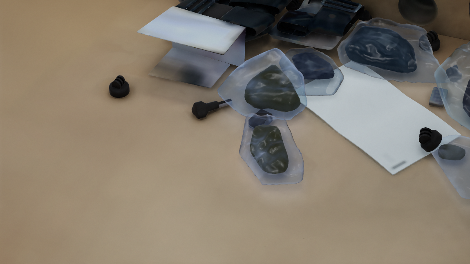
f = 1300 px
- Would a ruler show the large clear bag at (386, 59) as wider than 0.2 m?
(A) Yes (B) No
- (B) No
